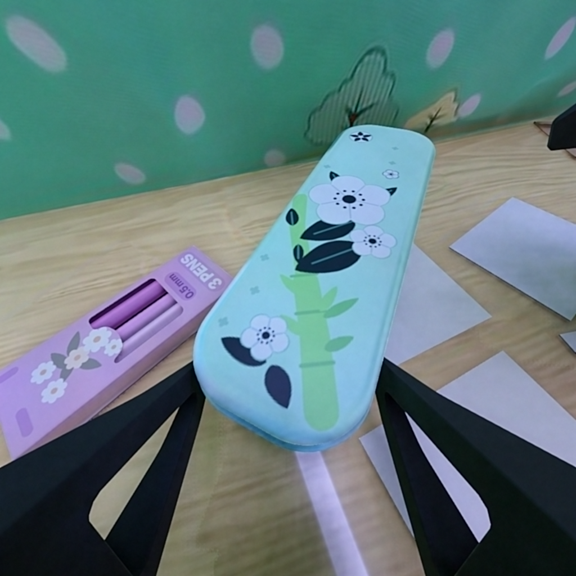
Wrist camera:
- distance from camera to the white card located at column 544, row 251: 197mm
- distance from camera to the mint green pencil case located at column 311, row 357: 85mm
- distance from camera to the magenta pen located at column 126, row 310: 165mm
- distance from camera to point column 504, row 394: 137mm
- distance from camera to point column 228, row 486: 120mm
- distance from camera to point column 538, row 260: 192mm
